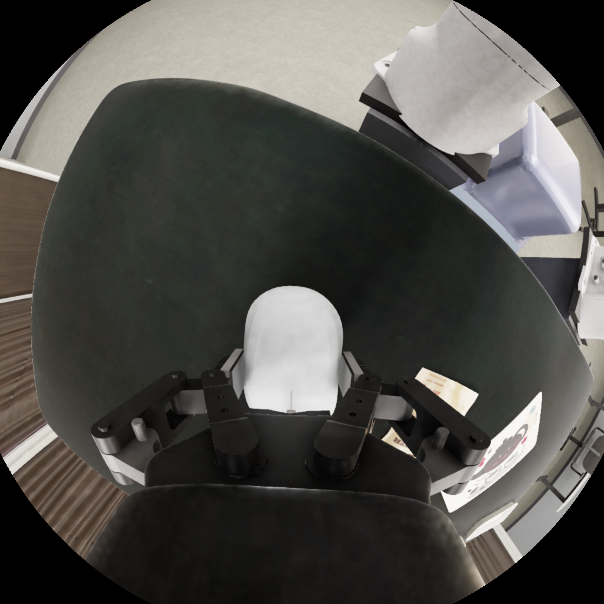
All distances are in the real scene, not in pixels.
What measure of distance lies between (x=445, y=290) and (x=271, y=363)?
0.200m

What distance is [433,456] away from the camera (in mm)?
57

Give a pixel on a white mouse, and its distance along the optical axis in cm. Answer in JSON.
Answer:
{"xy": [305, 329], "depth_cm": 12.0}

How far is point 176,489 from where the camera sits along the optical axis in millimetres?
21

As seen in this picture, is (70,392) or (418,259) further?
(70,392)

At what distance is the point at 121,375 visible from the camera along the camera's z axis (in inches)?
8.89

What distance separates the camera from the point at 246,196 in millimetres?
200

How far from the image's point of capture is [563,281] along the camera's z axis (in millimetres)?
260

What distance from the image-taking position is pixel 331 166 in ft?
0.646

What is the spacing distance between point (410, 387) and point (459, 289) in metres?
0.182

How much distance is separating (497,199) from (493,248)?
0.676 feet

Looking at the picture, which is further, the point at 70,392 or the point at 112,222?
the point at 70,392

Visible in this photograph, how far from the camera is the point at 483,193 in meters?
0.313

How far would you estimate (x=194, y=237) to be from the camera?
0.205m

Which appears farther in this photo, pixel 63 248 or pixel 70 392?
pixel 70 392

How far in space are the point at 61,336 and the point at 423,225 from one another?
1.685 ft

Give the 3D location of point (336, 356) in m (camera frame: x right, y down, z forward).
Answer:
(0.020, 0.031, 0.129)

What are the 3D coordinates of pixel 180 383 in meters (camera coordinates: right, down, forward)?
(-0.056, 0.037, 0.092)
